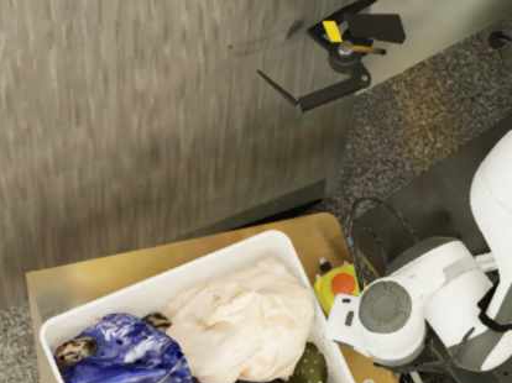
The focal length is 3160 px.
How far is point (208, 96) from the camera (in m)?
4.633
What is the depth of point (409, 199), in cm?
452.1
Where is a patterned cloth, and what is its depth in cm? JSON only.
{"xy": [72, 356], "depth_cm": 444.0}
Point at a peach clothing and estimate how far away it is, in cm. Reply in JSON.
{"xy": [278, 310], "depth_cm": 440.8}
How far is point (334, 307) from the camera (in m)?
4.193
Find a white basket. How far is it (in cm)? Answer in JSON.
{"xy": [250, 248], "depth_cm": 447.7}
